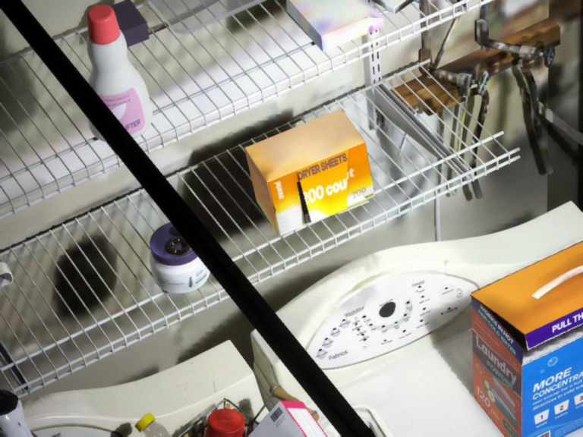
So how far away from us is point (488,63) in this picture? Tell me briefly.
Estimated at 12.5 feet.
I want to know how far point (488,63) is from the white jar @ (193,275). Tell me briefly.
roughly 2.7 feet
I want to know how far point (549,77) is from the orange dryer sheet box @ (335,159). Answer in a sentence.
The distance is about 2.6 feet.
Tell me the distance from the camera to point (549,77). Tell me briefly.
Roughly 13.1 feet.
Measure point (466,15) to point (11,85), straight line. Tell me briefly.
roughly 3.1 feet
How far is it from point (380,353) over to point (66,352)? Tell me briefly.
Around 2.0 feet.
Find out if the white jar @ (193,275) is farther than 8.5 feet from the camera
yes
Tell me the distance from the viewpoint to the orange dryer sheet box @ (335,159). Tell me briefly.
Looks like 11.0 feet.
